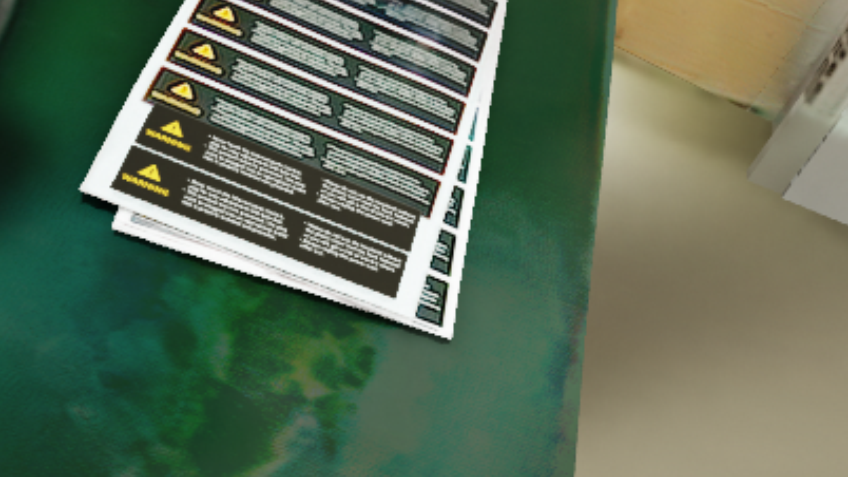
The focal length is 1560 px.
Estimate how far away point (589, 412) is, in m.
1.712
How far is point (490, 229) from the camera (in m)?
0.648
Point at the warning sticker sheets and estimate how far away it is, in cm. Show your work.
Location: (205, 201)
Edge pixels: (120, 166), (401, 278)
Apparent size = sqrt((401 - 120)^2 + (278 - 166)^2) = 302 px
Real size ≈ 11.0 cm
Distance from the camera = focal length * real size / apparent size = 1560 * 11.0 / 302 = 56.8 cm
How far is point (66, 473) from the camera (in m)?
0.490
